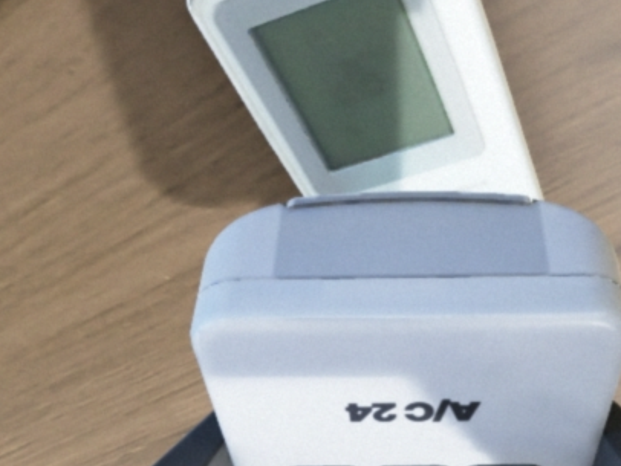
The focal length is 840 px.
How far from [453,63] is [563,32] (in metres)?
0.031

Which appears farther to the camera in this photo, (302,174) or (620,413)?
(302,174)

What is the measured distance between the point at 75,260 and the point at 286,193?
61 mm

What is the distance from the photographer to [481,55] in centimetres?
14.0

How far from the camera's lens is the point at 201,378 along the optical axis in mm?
258

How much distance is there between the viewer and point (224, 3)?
13.7 cm

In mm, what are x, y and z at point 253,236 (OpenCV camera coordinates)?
(-6, 0, 88)

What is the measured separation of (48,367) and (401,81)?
161 mm

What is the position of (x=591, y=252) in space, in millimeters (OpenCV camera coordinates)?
(28, 2, 82)

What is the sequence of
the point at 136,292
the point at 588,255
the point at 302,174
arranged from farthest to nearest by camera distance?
the point at 136,292
the point at 302,174
the point at 588,255

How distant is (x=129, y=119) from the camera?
0.605 feet

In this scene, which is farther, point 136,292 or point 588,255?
point 136,292

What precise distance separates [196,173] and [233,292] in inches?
4.50

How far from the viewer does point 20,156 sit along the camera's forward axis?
0.195 meters

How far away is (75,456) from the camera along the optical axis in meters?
0.300

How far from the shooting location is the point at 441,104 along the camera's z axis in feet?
0.488

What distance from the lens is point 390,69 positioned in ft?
0.472
